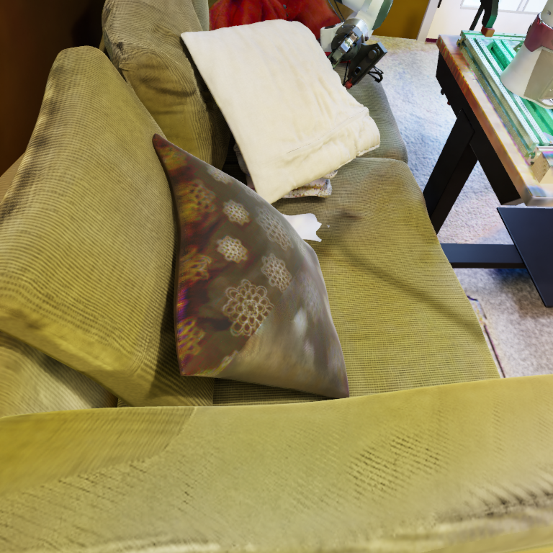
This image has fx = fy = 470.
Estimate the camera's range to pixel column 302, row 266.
The depth is 90 centimetres.
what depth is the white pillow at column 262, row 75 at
Maybe 104 centimetres.
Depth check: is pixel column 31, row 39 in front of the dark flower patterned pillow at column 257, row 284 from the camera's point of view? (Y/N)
N
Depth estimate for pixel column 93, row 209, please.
Close to 65 centimetres.
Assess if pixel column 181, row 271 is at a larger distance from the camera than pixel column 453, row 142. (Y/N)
N
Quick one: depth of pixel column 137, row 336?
68 centimetres from the camera.
